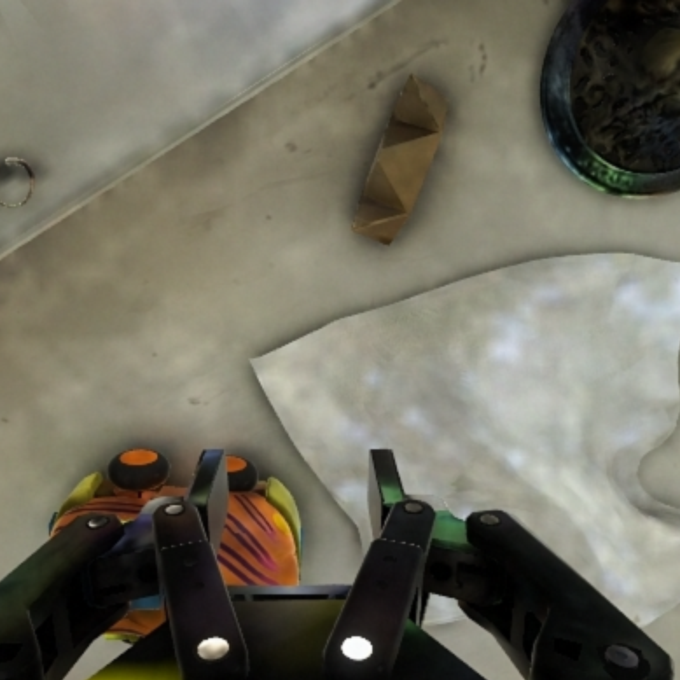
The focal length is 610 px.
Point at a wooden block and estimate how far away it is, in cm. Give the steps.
Position in the image: (415, 147)
Endpoints: (377, 150), (427, 170)
Span in pixels = sqrt((427 - 377)**2 + (170 - 150)**2) = 54 px
True span ~ 2.2 cm
Depth = focal length * true span / span in pixels = 610 * 2.2 / 54 = 24.9 cm
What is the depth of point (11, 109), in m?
0.194
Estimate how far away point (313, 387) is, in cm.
29.0
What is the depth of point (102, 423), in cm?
30.1
